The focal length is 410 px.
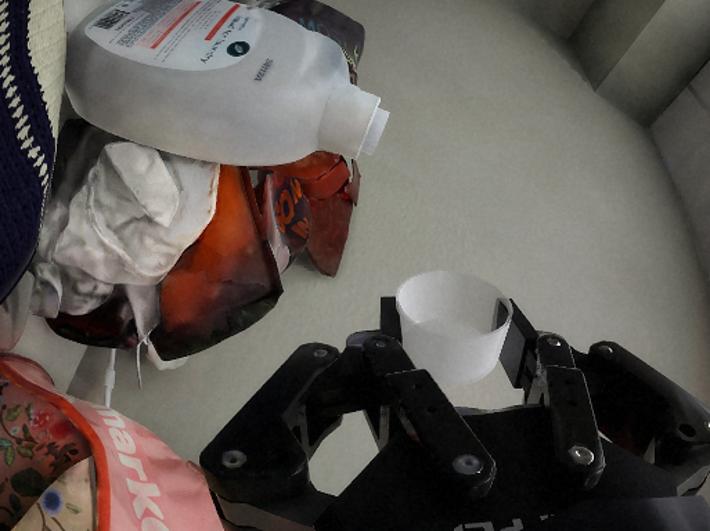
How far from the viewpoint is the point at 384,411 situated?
10.4 cm

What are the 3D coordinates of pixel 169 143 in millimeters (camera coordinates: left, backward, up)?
(142, -282, 95)

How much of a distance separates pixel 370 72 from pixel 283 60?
2.835ft

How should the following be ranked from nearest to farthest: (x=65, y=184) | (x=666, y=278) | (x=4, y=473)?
(x=4, y=473)
(x=65, y=184)
(x=666, y=278)

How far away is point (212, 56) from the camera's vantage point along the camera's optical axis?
258 mm

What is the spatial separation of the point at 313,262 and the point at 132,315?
300mm

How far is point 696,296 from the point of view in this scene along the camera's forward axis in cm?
101.2

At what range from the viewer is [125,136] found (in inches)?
11.30

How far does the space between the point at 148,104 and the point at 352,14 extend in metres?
1.258

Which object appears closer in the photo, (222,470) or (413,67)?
(222,470)

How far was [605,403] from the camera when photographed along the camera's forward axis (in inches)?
4.76

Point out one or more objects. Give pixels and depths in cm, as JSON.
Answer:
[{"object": "white laundry detergent jug", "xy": [251, 104], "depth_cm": 26.7}, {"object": "white crumpled cloth", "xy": [103, 237], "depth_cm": 29.1}]

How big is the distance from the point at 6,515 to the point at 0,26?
32.3 cm

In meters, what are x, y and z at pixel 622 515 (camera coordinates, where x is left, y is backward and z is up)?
(-0.033, -0.036, -0.031)

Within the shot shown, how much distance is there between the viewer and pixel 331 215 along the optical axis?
0.672m

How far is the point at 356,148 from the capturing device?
1.034 ft

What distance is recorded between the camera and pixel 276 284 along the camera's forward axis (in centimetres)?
38.5

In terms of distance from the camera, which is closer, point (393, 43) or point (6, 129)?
point (6, 129)
